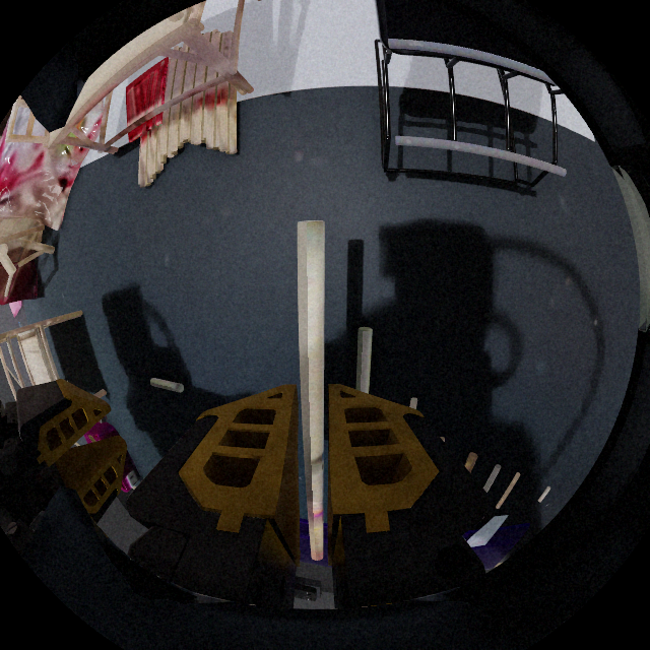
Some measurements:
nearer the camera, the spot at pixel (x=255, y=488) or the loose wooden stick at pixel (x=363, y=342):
spot at pixel (x=255, y=488)
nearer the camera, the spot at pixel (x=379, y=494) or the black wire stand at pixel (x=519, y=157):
spot at pixel (x=379, y=494)
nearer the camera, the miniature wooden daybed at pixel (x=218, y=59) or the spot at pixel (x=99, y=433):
miniature wooden daybed at pixel (x=218, y=59)
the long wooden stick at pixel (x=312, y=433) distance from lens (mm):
97
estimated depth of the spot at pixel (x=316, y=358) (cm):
8.8
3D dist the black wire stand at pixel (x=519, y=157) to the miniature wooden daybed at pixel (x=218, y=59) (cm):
14.1
